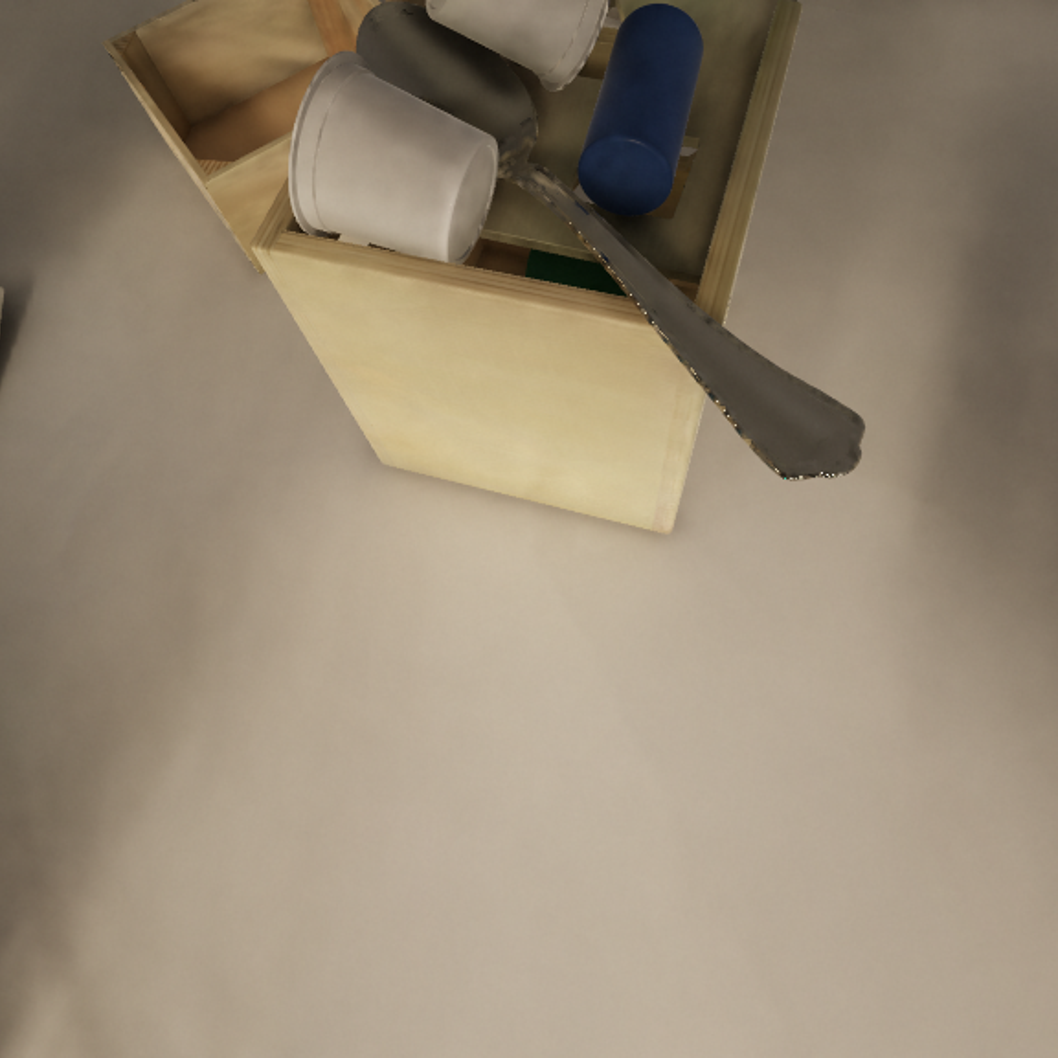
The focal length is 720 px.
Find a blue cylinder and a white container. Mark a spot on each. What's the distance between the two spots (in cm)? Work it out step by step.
Blue cylinder: pixel (658, 105), depth: about 20.4 cm
White container: pixel (353, 147), depth: about 18.9 cm
Gap in the image plane: about 8.5 cm
Depth gap = 20.4 - 18.9 = 1.5 cm
Straight-line distance = sqrt(gap in the image plane^2 + depth gap^2) = sqrt(8.5^2 + 1.5^2) = 8.6 cm
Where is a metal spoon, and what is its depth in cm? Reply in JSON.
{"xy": [776, 403], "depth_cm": 17.7}
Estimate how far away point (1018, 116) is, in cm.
39.9
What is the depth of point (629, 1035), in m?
0.252
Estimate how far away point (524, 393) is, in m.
0.244
